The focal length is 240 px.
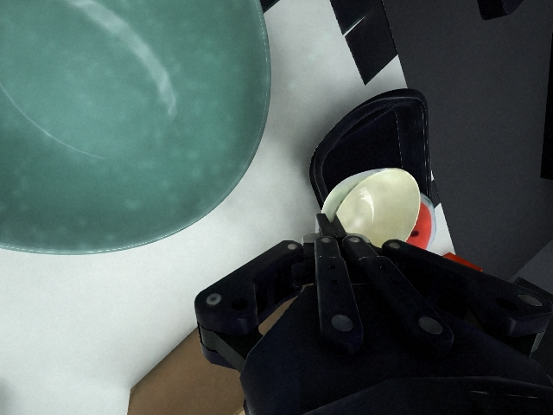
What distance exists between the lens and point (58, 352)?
0.724 feet

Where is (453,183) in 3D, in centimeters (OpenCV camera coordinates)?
(126.1, -17.0, 171.3)

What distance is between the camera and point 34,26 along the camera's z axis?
13.2 cm

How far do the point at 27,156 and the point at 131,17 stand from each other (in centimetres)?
10.2

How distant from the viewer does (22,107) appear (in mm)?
140

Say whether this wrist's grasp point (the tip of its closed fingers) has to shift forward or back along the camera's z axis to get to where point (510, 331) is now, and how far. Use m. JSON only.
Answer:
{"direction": "back", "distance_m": 0.093}

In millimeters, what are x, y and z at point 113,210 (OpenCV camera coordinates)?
(-94, 2, 139)

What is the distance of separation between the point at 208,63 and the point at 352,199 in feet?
0.467

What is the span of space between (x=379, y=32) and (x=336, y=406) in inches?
11.53

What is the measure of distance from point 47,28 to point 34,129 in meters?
0.057

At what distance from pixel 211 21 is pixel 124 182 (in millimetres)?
110

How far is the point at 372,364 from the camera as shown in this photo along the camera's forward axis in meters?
0.065

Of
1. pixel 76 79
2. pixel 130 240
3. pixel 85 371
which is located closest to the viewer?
pixel 130 240

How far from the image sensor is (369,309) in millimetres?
84

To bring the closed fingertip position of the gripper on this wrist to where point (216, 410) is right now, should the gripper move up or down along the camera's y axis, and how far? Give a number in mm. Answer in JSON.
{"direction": "down", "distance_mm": 150}

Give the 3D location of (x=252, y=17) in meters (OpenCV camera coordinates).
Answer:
(-0.011, -0.089, 0.112)

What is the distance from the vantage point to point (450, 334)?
67mm

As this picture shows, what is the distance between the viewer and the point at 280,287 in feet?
0.409

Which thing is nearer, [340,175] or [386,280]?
[386,280]

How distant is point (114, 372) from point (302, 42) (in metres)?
0.373

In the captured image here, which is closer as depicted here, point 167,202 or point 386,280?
point 386,280

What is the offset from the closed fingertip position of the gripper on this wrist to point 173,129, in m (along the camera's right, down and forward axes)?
(-0.110, -0.070, 0.004)

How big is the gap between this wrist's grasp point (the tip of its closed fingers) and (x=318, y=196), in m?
0.074

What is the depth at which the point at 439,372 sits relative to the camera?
6.3 cm

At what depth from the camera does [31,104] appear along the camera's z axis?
14.2 cm

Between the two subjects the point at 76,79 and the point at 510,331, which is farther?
the point at 76,79

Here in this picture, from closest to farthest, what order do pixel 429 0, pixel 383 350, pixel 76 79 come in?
pixel 383 350
pixel 76 79
pixel 429 0
